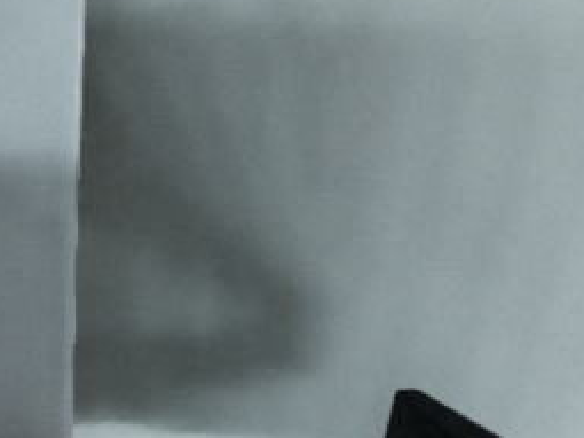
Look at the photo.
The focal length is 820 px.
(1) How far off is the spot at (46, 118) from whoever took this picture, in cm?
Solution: ~7.3 cm
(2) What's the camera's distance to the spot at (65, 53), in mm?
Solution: ~70 mm
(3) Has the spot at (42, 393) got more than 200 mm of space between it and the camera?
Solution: no
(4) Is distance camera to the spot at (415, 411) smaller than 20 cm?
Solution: yes
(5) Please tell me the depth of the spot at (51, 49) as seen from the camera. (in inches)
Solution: ~2.8 in
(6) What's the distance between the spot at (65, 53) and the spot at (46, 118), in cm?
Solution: ~0.6 cm
